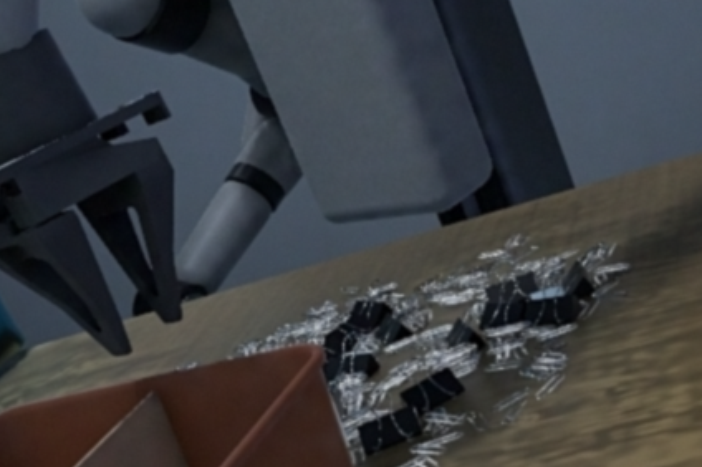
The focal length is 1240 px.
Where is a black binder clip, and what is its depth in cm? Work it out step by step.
Position in the image: (411, 428)
Opposite edges: (357, 430), (413, 407)
Apparent size = √((413 - 357)² + (430 - 407)²) = 61 px
Real size ≈ 3.2 cm
Depth = focal length × real size / apparent size = 1240 × 3.2 / 61 = 65.0 cm
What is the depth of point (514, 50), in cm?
121.6
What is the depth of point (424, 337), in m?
0.772
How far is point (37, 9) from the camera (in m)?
0.539
